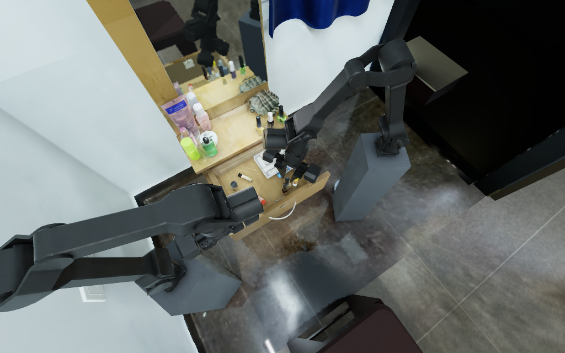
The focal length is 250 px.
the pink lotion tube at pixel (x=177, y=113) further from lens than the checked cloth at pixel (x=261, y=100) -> No
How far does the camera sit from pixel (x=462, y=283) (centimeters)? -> About 125 centimetres
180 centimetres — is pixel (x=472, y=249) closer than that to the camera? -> Yes
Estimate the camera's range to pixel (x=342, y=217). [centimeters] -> About 133 centimetres
